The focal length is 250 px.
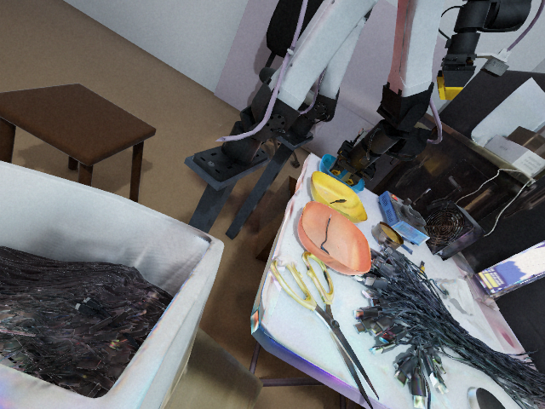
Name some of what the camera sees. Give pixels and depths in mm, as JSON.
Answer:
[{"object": "black cables", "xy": [122, 279], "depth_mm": 415}, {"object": "crumpled whitish sheet", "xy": [459, 292], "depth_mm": 542}, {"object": "phone", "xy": [497, 282], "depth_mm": 614}, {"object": "cooling fan", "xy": [443, 233], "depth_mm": 691}]

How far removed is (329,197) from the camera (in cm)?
61.7

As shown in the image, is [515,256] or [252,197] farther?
[252,197]

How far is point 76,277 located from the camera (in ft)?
1.32

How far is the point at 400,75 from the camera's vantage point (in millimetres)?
459

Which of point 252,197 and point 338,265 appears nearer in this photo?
point 338,265

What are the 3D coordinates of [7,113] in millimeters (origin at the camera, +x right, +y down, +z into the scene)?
(-604, -206, 551)

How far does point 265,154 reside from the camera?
0.58 metres

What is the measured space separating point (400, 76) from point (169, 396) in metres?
0.67

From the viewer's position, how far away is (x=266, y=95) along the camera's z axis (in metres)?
0.43

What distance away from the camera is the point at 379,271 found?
42.4 cm

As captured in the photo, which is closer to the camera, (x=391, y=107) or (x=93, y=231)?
(x=93, y=231)

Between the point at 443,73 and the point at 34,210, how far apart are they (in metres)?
0.91

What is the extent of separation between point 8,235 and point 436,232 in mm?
970

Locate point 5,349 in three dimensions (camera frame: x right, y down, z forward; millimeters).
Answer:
(-347, 189, 314)

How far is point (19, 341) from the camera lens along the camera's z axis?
316 mm

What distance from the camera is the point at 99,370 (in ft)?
1.00

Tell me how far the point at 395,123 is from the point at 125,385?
56.5cm
